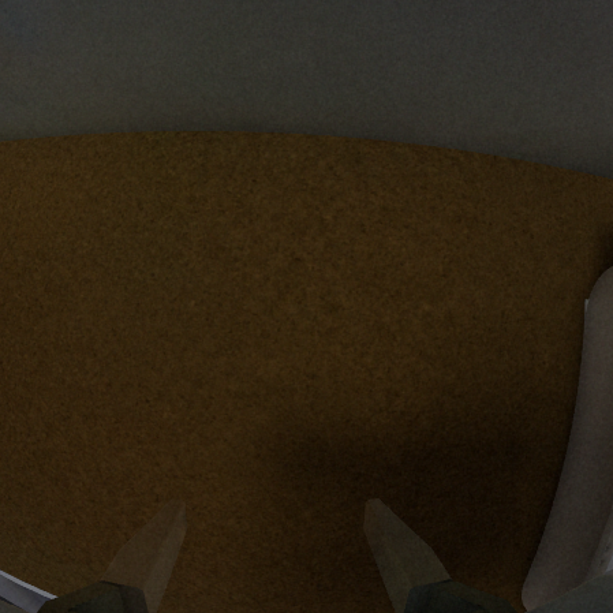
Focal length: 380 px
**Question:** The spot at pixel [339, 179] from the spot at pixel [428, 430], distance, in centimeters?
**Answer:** 20 cm

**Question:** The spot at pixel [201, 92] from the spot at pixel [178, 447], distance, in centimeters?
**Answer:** 26 cm

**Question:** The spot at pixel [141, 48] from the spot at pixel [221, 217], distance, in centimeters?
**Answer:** 14 cm

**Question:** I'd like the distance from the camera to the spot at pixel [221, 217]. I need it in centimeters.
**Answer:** 28 cm

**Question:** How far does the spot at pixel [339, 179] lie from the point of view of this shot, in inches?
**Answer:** 11 in

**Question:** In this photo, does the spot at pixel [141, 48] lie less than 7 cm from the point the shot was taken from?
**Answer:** No

